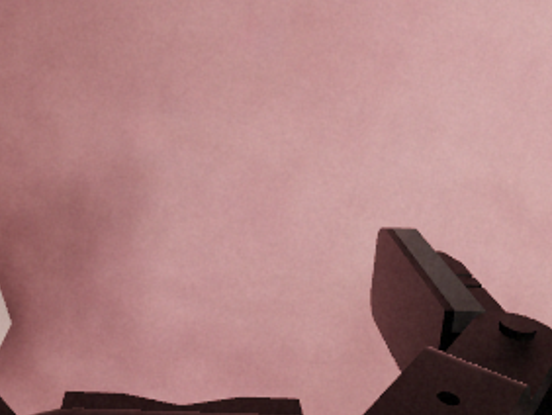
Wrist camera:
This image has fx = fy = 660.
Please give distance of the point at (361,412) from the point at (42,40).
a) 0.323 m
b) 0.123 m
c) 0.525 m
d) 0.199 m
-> d
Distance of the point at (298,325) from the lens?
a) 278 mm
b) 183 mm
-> a
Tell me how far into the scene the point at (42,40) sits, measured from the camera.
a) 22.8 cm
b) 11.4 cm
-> a
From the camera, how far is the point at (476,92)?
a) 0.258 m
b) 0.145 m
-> a
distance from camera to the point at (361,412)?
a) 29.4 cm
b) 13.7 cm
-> a
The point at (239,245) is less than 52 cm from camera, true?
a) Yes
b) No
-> a
